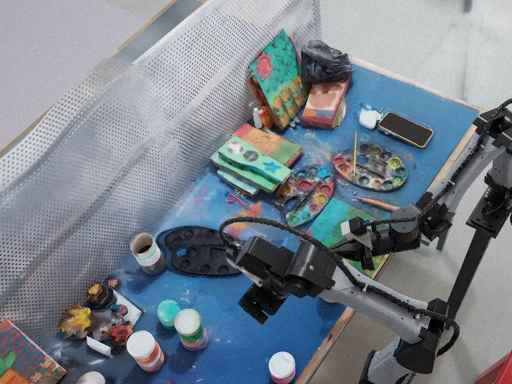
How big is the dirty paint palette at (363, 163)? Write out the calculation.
Actual span ≈ 20.7 cm
Edges: (339, 154), (405, 180)
Span in pixels = √((405 - 339)² + (180 - 154)²) = 71 px
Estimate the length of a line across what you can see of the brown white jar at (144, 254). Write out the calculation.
Actual span ≈ 6.2 cm
Edges: (136, 259), (158, 247)
Span in pixels = √((158 - 136)² + (259 - 247)²) = 25 px
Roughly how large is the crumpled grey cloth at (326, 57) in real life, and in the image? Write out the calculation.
Actual span ≈ 12.4 cm
Edges: (325, 43), (328, 83)
Span in pixels = √((328 - 325)² + (83 - 43)²) = 40 px
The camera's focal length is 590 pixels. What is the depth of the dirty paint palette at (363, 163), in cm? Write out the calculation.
Distance from the camera = focal length · actual span / span in pixels = 590 · 20.7 / 71 = 172.0 cm
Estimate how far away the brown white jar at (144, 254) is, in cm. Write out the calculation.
Distance from the camera = focal length · actual span / span in pixels = 590 · 6.2 / 25 = 146.3 cm
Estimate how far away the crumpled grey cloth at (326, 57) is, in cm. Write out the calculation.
Distance from the camera = focal length · actual span / span in pixels = 590 · 12.4 / 40 = 182.9 cm
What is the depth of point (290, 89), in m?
1.820
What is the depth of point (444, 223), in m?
1.279
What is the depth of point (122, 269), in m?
1.607
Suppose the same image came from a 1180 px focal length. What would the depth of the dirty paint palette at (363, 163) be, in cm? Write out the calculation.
Distance from the camera = focal length · actual span / span in pixels = 1180 · 20.7 / 71 = 344.0 cm
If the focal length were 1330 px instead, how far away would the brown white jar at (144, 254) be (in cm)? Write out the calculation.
Distance from the camera = focal length · actual span / span in pixels = 1330 · 6.2 / 25 = 329.8 cm
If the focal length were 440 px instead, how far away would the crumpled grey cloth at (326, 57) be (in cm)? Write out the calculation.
Distance from the camera = focal length · actual span / span in pixels = 440 · 12.4 / 40 = 136.4 cm
